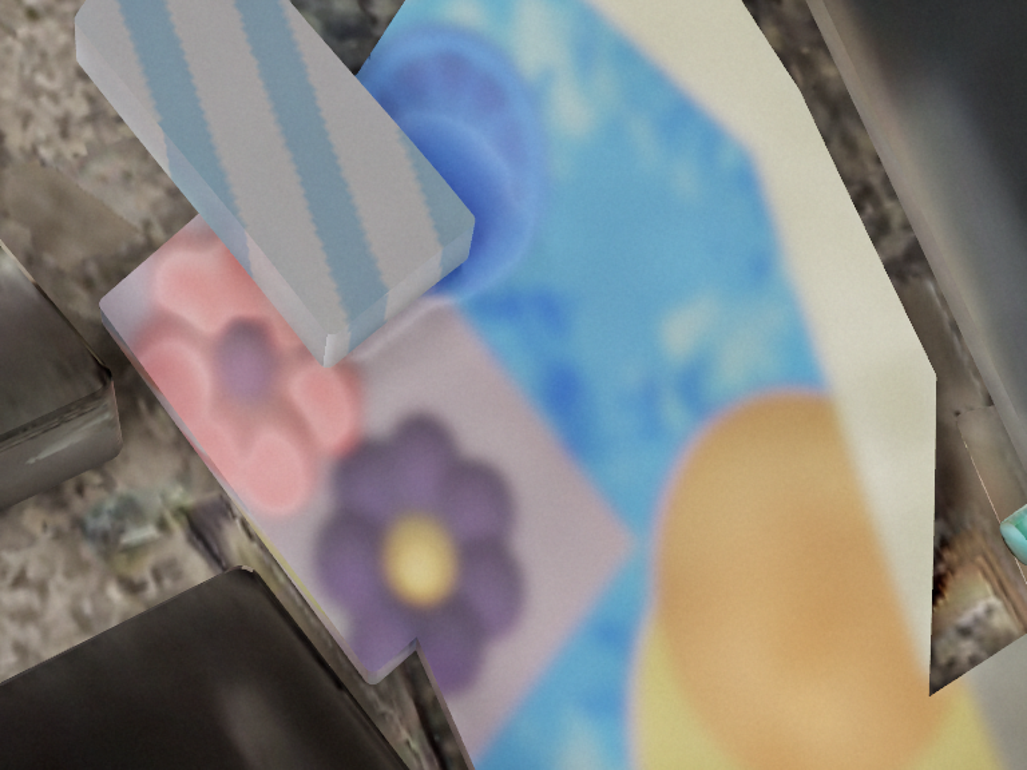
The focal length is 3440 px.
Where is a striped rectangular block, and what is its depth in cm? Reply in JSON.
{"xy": [383, 225], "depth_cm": 73.7}
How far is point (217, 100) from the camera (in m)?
0.75
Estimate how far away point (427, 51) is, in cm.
77.6
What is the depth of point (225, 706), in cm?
67.0
